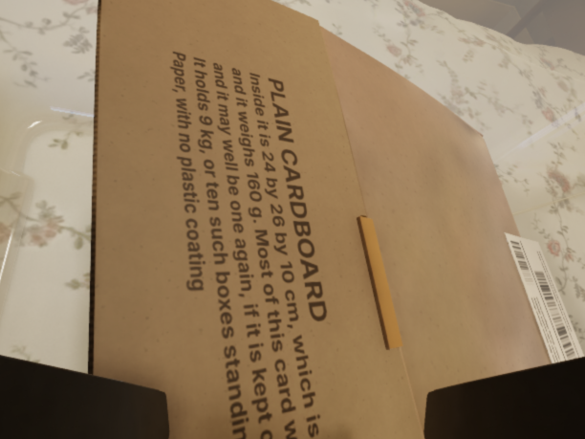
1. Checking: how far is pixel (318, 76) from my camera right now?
~163 mm.
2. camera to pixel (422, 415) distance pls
~124 mm.
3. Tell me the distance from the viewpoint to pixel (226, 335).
~98 mm.
